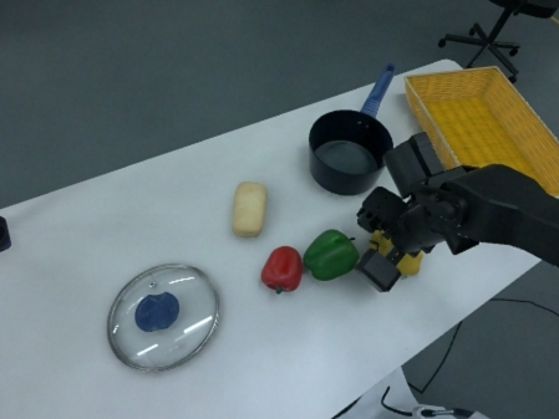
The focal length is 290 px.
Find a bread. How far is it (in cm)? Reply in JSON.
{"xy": [250, 205], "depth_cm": 52.7}
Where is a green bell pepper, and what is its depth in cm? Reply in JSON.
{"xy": [336, 257], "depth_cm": 48.4}
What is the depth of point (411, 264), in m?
0.507
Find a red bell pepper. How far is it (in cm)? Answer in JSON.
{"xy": [285, 269], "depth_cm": 46.4}
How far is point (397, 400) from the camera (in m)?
1.022
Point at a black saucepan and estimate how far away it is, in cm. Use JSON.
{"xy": [344, 144], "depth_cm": 66.7}
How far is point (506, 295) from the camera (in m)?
1.364
